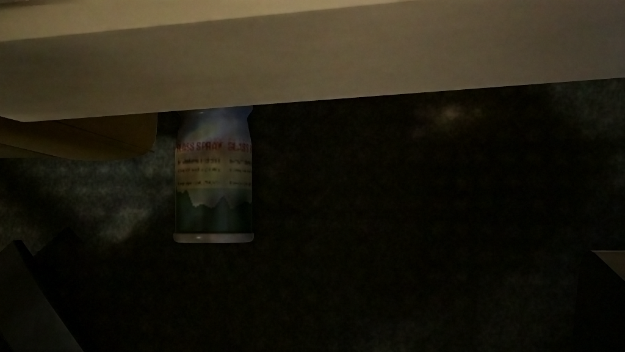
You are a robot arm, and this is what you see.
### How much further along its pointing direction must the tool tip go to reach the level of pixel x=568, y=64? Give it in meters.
0.133 m or so.

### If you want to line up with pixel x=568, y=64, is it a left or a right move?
right

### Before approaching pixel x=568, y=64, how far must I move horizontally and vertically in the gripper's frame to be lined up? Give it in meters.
Move 0.087 m right and 0.021 m up.

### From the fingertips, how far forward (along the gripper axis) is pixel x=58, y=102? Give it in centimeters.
16.0 cm or so.

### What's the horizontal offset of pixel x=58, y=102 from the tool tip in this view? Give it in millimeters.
83 mm left or so.

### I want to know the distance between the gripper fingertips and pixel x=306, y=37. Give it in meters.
It's 0.099 m.

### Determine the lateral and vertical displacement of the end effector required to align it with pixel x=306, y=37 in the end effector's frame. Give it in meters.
It's 0.006 m right and 0.031 m up in the gripper's frame.

